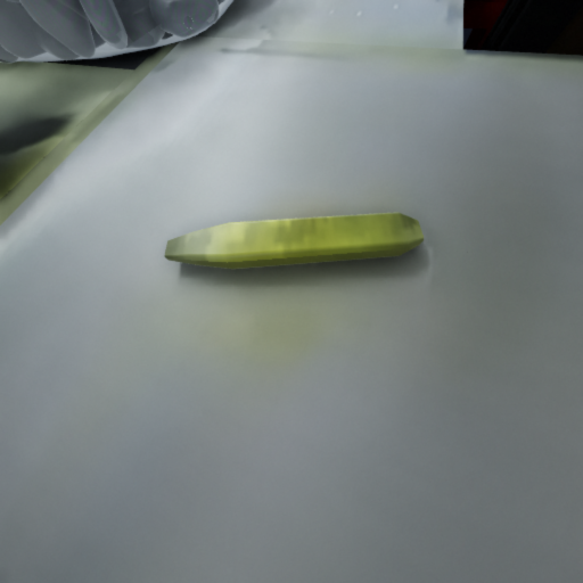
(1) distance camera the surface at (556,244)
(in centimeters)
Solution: around 8.9 cm
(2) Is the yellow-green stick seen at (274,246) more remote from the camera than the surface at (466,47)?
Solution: no
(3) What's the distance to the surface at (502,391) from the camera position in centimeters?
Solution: around 7.0 cm
